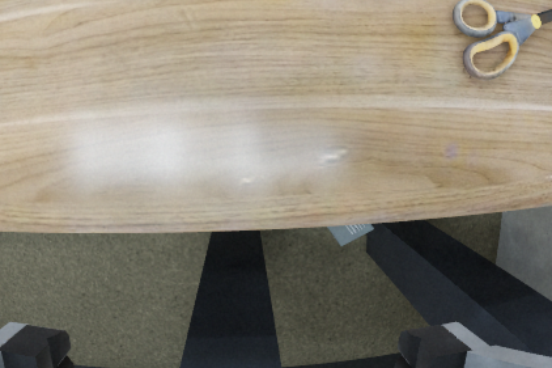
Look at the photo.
Question for the scene: gripper goes 0.1 metres ahead in its facing direction — is the spot at pixel [223, 166] still beyond it? Yes or no?
yes
Question for the scene: gripper goes 0.1 metres ahead in its facing direction — is the spot at pixel [437, 197] still beyond it? Yes or no?
yes
Question for the scene: gripper goes 0.12 metres ahead in its facing direction — is the spot at pixel [258, 108] still beyond it? Yes or no?
yes
For the spot at pixel [437, 197], what's the left/right correction for the gripper?
0.198 metres right
Tell me the up/down offset of the spot at pixel [258, 108] relative to the end effector's line of sight in the wrist image.
0.086 metres up
Does aligning the hand with the spot at pixel [258, 108] involve moving right? Yes or no?
yes
